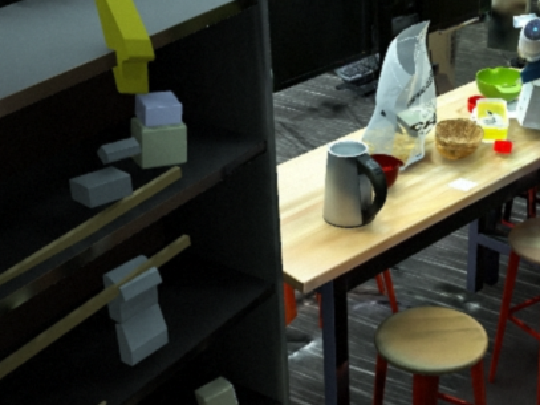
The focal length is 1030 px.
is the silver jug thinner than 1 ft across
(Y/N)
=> Y.
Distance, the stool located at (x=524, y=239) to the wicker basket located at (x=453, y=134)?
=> 1.5 ft.
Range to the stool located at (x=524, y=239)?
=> 11.7 ft.
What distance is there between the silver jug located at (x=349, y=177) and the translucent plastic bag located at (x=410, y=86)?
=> 1.3 ft.
